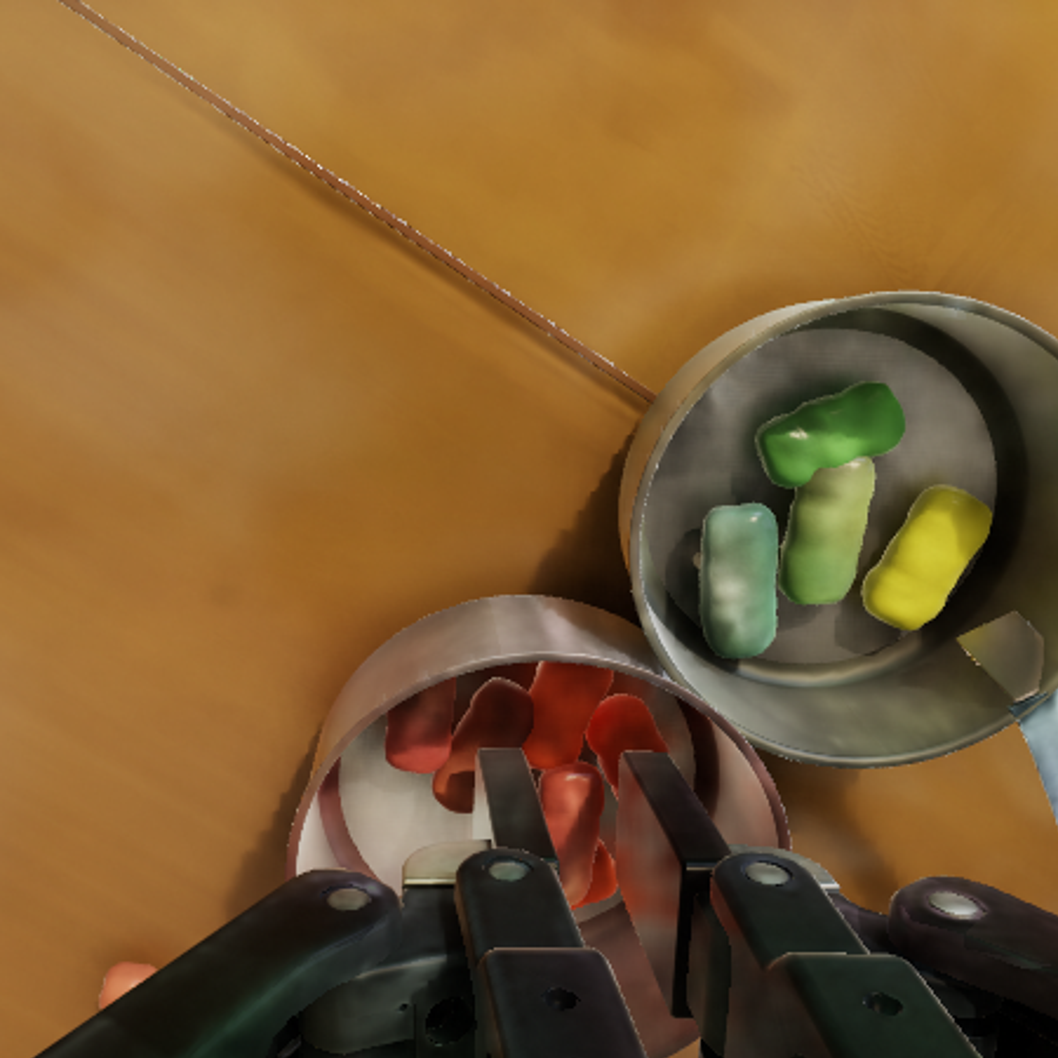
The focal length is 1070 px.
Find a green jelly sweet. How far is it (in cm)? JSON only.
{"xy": [838, 419], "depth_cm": 15.5}
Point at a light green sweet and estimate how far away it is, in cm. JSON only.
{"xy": [826, 511], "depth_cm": 15.9}
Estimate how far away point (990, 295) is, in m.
0.160
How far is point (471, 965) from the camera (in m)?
0.107
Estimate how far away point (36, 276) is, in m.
0.161
